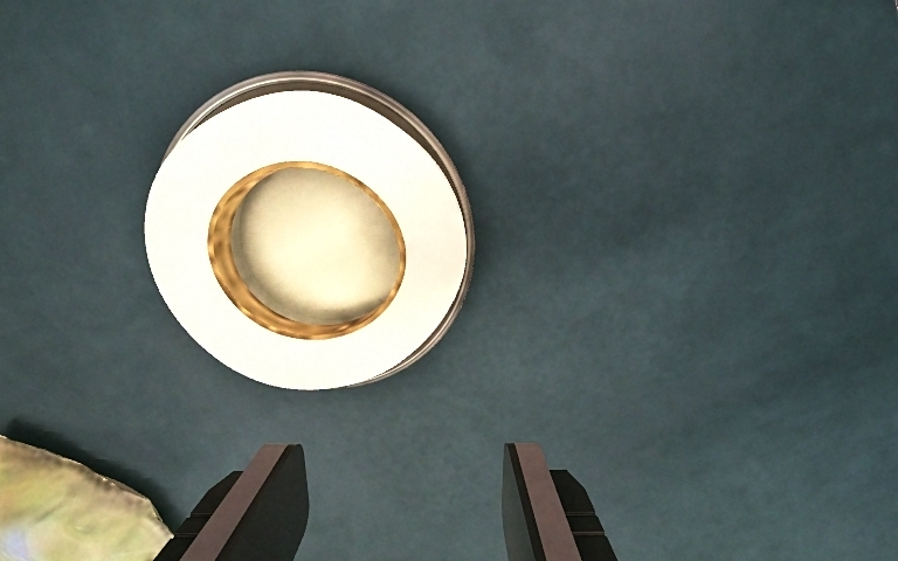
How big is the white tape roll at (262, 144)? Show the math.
Actual size ≈ 12.0 cm
Edges: (195, 129), (415, 349)
Size in the image = √((415 - 195)² + (349 - 129)²) = 311 px
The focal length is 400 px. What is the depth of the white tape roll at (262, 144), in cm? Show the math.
Distance from the camera = focal length · actual size / size in the image = 400 · 12.0 / 311 = 15.4 cm
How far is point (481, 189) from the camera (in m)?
0.179
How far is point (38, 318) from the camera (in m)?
0.196
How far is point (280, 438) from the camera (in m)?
0.215
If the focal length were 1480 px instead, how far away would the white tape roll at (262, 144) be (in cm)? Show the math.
Distance from the camera = focal length · actual size / size in the image = 1480 · 12.0 / 311 = 57.1 cm
